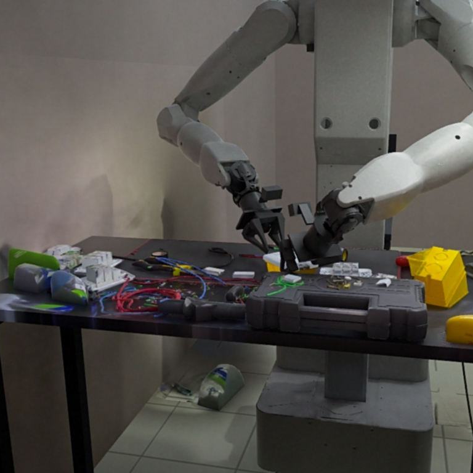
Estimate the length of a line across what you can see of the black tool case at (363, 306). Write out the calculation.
Physical size ≈ 30.9 cm
Endpoints: (246, 299), (427, 311)
Apparent size = √((427 - 246)² + (311 - 299)²) = 181 px
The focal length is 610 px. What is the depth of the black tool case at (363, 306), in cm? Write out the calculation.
Distance from the camera = focal length × physical size / apparent size = 610 × 30.9 / 181 = 104.1 cm
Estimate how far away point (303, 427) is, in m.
1.71
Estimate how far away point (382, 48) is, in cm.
145.9
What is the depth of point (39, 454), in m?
1.59
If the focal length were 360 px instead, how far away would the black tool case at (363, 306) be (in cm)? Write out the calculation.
Distance from the camera = focal length × physical size / apparent size = 360 × 30.9 / 181 = 61.5 cm
